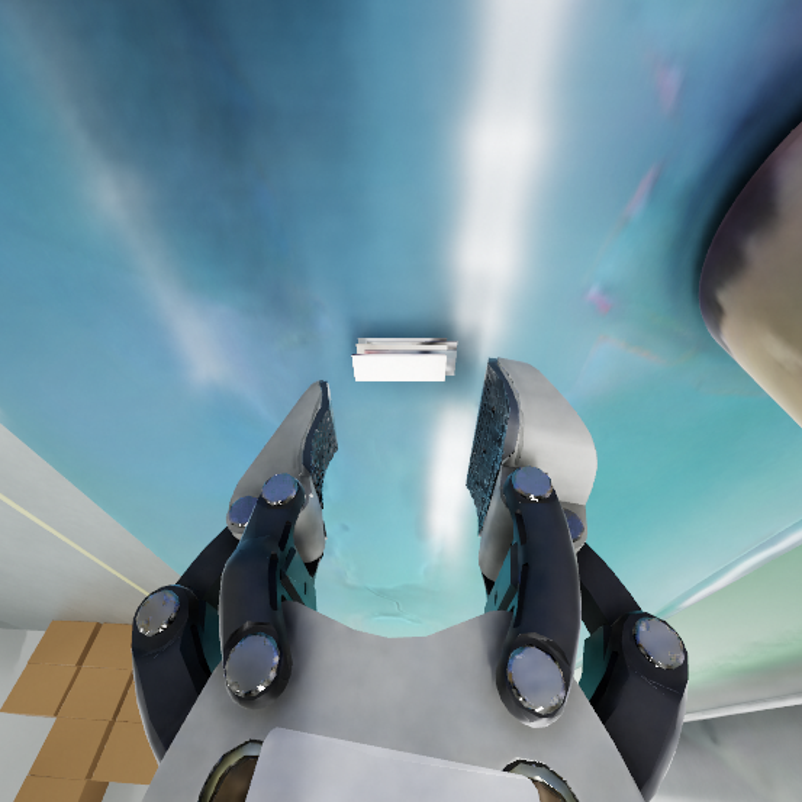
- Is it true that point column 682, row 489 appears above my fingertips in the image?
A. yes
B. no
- B
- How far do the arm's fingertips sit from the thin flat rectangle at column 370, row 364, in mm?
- 15 millimeters
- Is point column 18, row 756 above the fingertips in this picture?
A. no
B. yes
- A
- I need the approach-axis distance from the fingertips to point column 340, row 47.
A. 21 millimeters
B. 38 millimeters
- A
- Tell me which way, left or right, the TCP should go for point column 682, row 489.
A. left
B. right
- B
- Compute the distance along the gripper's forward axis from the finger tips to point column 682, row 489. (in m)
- 0.020 meters
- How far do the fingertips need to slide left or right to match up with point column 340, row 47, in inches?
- left: 0.7 inches
